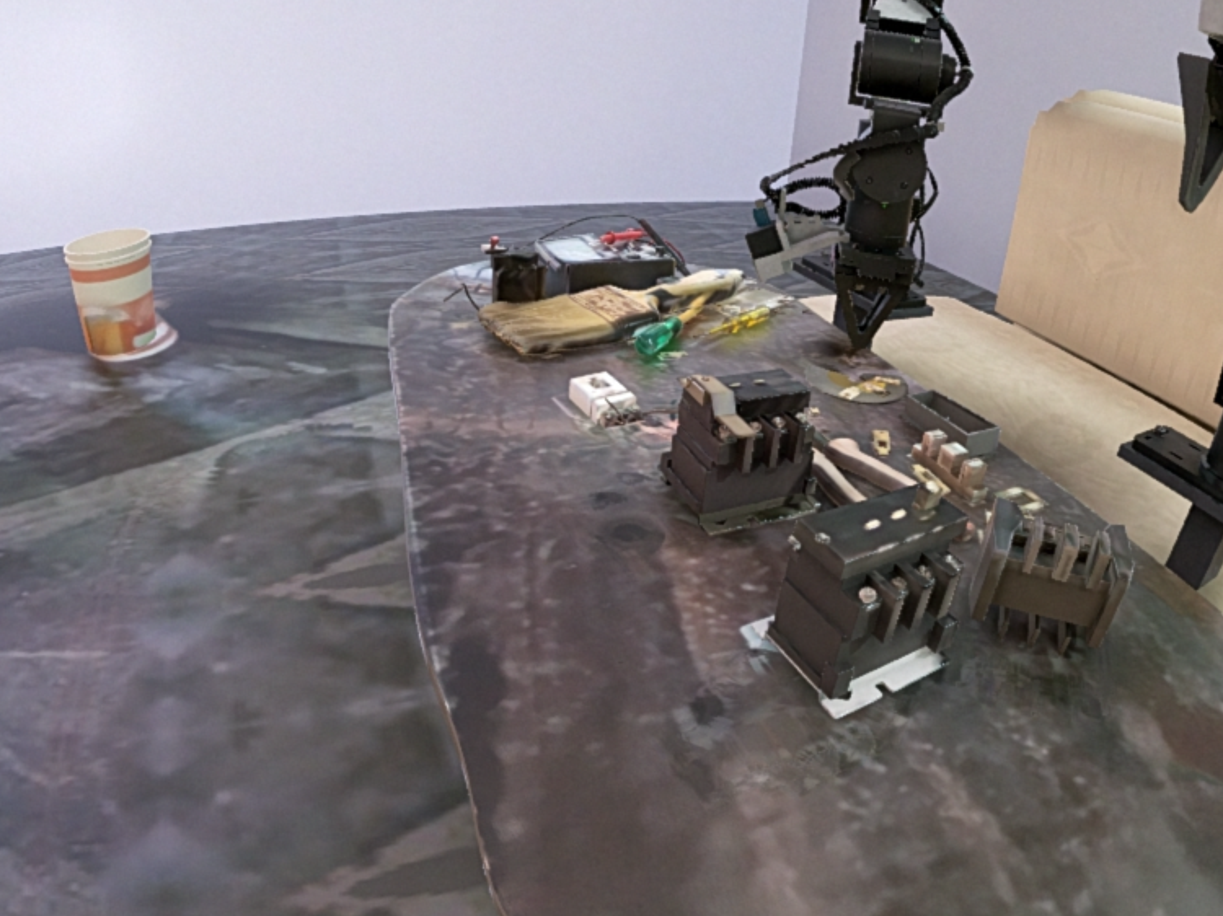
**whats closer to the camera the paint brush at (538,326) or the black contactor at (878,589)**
The black contactor.

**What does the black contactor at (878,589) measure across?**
0.100 meters.

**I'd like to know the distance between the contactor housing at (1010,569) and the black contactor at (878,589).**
0.104 meters.

